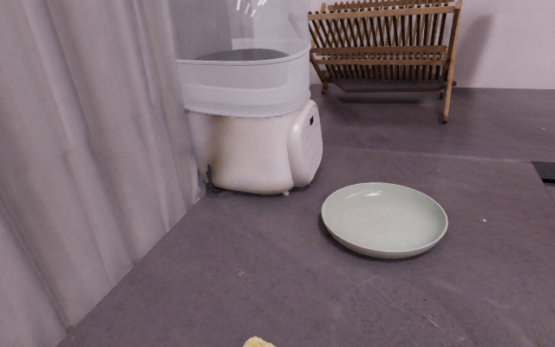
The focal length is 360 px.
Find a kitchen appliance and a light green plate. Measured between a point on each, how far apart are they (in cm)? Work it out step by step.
Kitchen appliance: at (237, 139), depth ≈ 63.6 cm
Light green plate: at (375, 226), depth ≈ 60.2 cm
Gap across the image ≈ 27.6 cm
Depth gap = 63.6 − 60.2 = 3.4 cm
Straight-line distance = √(gap across the image² + depth gap²) = √(27.6² + 3.4²) = 27.8 cm
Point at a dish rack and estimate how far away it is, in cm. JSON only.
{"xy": [427, 79], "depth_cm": 118.4}
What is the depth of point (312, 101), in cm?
72.6
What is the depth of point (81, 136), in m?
0.449
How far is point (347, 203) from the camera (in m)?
0.666
